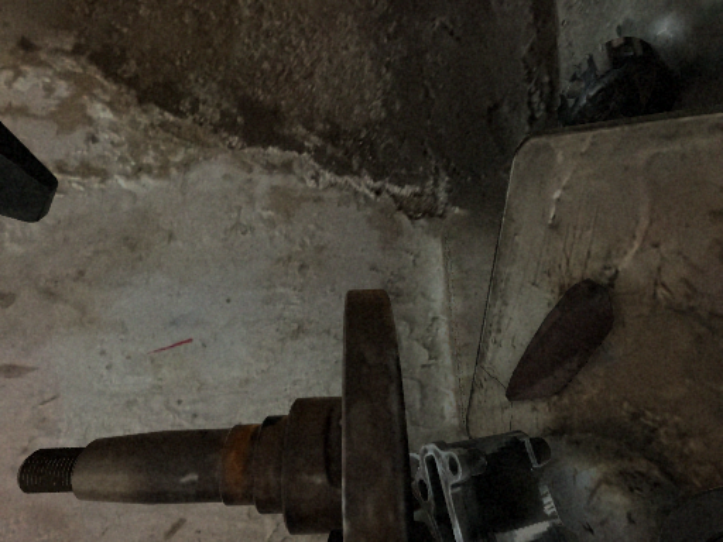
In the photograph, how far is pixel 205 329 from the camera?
335 millimetres

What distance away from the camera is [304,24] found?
0.405 metres

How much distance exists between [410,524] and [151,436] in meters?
0.085

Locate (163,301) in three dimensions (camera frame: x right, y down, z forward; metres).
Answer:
(-0.177, 0.027, 0.326)

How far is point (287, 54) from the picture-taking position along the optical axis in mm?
395

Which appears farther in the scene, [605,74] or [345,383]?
[605,74]

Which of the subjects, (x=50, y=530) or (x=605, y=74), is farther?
(x=605, y=74)

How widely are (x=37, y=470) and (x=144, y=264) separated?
24.8 cm

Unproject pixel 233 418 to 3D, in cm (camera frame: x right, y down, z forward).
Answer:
(-11.8, 13.6, 33.7)

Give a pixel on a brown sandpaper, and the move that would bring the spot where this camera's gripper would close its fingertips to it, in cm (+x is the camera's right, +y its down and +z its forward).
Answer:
[576, 321], offset (11.8, -3.5, 12.2)

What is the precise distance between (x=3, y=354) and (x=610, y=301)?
42.1 cm

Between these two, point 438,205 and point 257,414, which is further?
point 438,205

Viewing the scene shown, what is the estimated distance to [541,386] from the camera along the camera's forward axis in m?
0.230

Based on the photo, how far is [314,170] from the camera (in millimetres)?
387

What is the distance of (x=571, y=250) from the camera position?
0.213 m

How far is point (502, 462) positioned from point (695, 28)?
0.474 metres

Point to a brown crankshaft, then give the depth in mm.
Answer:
[325,446], 96 mm

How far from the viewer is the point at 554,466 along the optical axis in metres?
0.223

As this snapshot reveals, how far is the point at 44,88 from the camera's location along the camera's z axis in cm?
31.2
